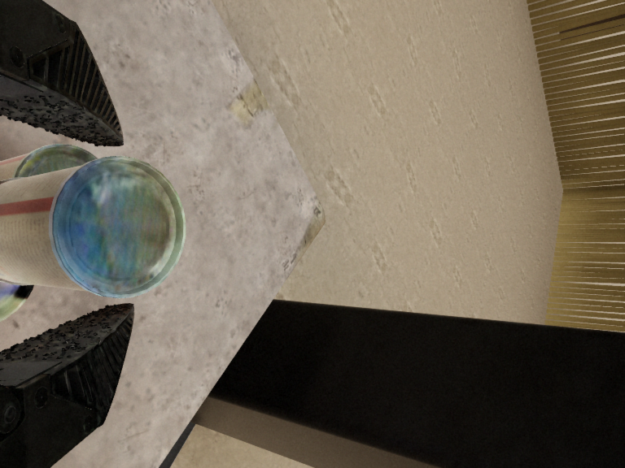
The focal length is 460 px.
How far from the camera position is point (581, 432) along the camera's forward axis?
1.133ft

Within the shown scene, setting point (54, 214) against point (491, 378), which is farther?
point (491, 378)

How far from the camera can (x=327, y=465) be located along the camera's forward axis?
1.839 ft

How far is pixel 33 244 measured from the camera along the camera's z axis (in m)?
0.159

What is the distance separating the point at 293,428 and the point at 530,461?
242mm

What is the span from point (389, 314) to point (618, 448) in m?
0.235

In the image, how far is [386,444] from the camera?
413mm

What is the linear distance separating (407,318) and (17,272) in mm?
389

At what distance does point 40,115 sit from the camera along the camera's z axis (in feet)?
0.490

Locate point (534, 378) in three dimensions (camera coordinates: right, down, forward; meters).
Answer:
(0.186, 0.121, 0.390)

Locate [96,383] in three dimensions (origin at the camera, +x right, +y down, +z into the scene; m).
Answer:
(-0.067, 0.047, 0.145)

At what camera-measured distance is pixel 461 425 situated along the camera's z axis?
1.279 feet

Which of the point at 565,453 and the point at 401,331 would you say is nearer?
the point at 565,453

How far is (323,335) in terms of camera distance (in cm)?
53.4

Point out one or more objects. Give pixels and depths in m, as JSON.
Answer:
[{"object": "small can", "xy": [63, 241], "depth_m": 0.152}]

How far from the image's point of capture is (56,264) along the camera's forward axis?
0.508 feet

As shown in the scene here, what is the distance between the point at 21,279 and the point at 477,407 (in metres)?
0.354

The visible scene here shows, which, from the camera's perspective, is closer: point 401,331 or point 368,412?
point 368,412
